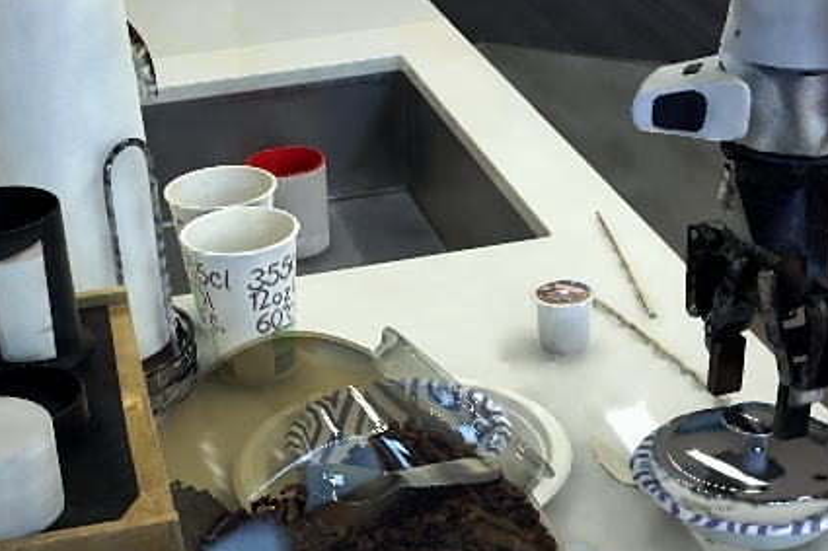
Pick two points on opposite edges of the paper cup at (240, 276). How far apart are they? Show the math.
Real span ~ 7.7 cm
Edge pixels: (196, 290), (295, 260)
Apparent span = sqrt((295 - 196)**2 + (290 - 260)**2) = 103 px
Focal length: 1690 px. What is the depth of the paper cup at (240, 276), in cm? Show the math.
Distance = focal length * real span / apparent span = 1690 * 7.7 / 103 = 126.3 cm
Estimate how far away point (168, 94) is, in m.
1.919
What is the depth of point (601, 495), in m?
1.114
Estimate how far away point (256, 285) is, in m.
1.226
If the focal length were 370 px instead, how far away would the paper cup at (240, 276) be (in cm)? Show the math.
Distance = focal length * real span / apparent span = 370 * 7.7 / 103 = 27.7 cm
